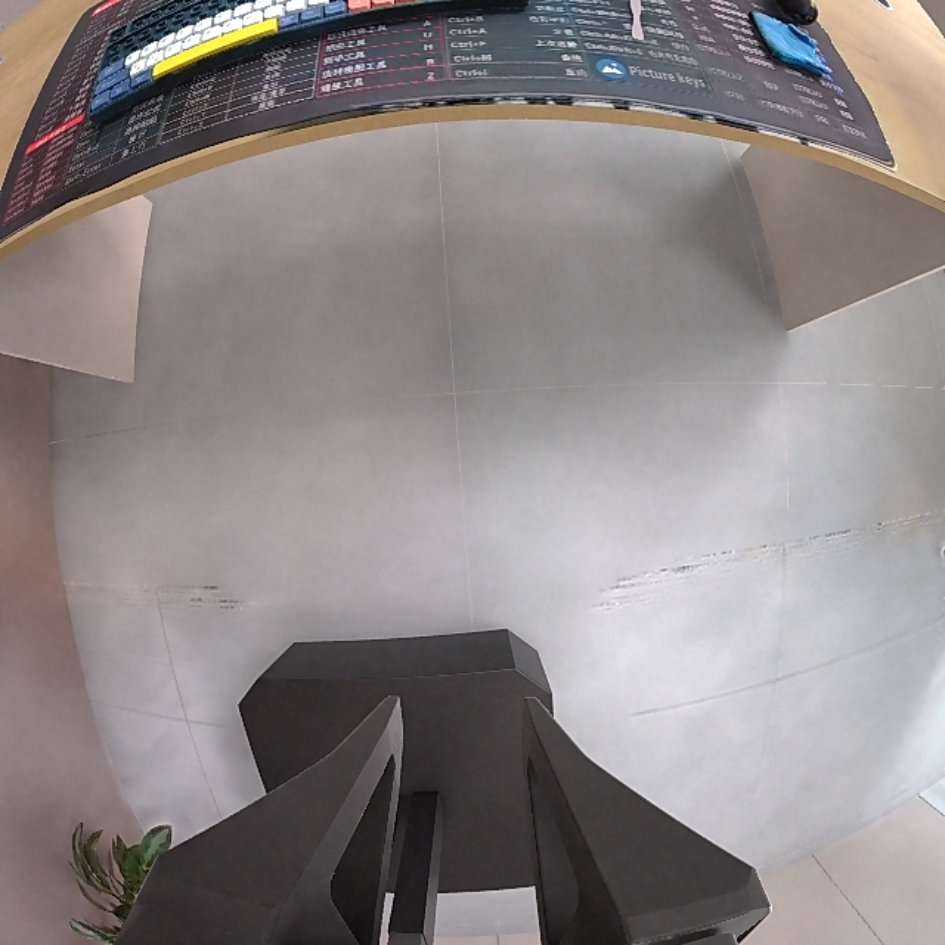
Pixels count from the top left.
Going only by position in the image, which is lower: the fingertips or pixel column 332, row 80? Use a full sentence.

In the image, the fingertips appear lower than pixel column 332, row 80.

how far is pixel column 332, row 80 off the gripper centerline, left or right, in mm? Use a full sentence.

Compared with the fingertips, pixel column 332, row 80 sits off to the side by 99 mm to the left.

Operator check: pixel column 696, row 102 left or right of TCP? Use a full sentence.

Relative to the gripper, pixel column 696, row 102 is on the right.

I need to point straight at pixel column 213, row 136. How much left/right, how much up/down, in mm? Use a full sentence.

For the TCP to aim directly at pixel column 213, row 136, the required in-plane correction is 190 mm to the left and 259 mm up.

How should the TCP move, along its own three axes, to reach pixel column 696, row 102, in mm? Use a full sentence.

The fingertips will meet pixel column 696, row 102 after a gripper-frame move of 171 mm to the right, 288 mm up and 230 mm forward.

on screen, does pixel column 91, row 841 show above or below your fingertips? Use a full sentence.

In the shot, pixel column 91, row 841 is below the fingertips.

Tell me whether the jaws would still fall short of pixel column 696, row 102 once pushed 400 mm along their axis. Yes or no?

no

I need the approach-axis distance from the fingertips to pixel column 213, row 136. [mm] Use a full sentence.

Along where the gripper points, the separation between its tips and pixel column 213, row 136 is 223 mm.

